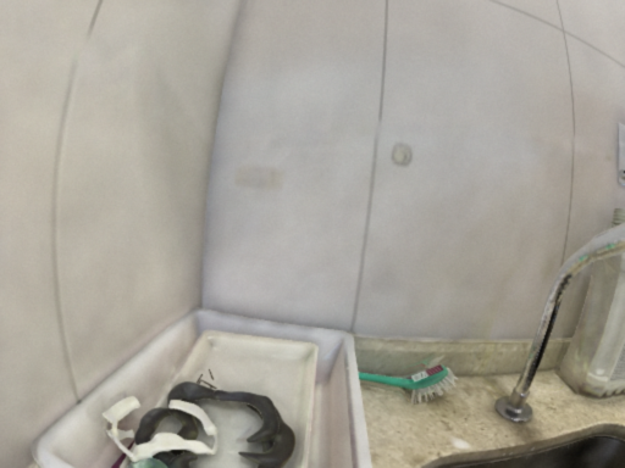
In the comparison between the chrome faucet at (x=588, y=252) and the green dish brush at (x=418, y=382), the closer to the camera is the chrome faucet.
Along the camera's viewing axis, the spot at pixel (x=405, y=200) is 38.1 cm out.
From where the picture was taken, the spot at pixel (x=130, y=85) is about 19.4 cm away.
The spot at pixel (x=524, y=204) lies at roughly 37.0 cm from the camera.
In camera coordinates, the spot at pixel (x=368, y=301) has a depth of 39.9 cm.
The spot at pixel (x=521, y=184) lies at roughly 36.7 cm from the camera.
